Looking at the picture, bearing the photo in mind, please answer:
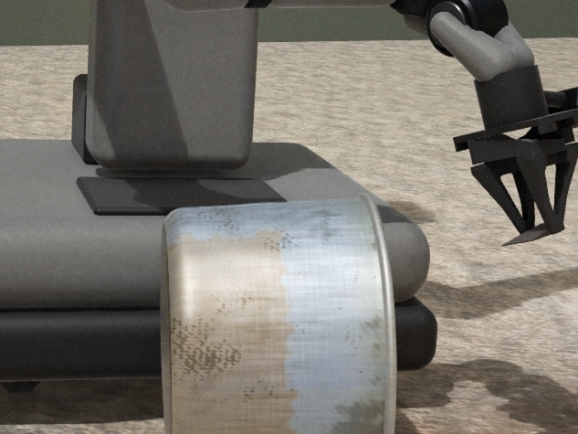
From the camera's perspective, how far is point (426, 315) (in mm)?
1492

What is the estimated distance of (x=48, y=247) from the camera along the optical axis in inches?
54.39

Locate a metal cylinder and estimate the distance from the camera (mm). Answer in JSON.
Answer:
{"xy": [238, 303], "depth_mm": 1181}

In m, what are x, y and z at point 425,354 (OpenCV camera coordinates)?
(0.135, 0.136, 1.493)

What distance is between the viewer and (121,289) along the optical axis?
4.614ft

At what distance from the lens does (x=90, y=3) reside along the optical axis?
156.0cm

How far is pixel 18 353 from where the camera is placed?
4.545 feet

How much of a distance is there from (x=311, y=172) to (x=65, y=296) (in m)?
0.40

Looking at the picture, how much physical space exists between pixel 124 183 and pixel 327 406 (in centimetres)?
44.2

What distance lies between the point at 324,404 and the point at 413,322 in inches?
12.35

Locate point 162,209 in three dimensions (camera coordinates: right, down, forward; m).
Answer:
(-0.121, -0.007, 1.437)

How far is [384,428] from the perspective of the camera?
120.0 cm

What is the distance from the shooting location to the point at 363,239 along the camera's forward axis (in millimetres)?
1221

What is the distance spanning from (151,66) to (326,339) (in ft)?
1.51

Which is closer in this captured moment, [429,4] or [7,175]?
[429,4]

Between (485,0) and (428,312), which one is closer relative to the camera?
(485,0)

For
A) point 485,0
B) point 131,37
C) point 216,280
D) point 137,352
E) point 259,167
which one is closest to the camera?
point 216,280

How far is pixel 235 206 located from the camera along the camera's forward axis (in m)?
1.27
